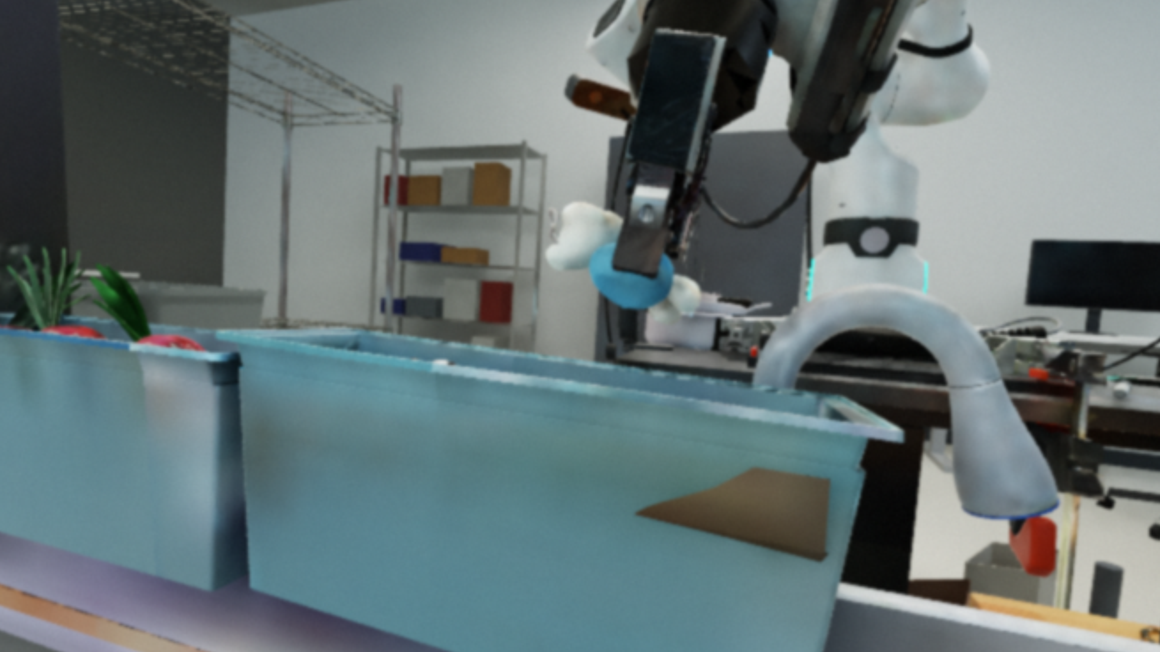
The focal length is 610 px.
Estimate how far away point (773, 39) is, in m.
0.345
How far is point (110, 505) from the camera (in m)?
0.310
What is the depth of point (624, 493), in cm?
21.7
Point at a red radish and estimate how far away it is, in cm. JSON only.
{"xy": [39, 316], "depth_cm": 38.1}
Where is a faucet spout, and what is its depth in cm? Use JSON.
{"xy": [997, 468], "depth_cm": 25.8}
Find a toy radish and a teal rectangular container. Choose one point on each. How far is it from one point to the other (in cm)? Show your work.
Toy radish: at (121, 296), depth ≈ 35.1 cm
Teal rectangular container: at (514, 459), depth ≈ 23.1 cm
Gap across the image ≈ 23.6 cm
Depth gap = 35.1 − 23.1 = 12.0 cm
Total distance = √(gap across the image² + depth gap²) = √(23.6² + 12.0²) = 26.5 cm
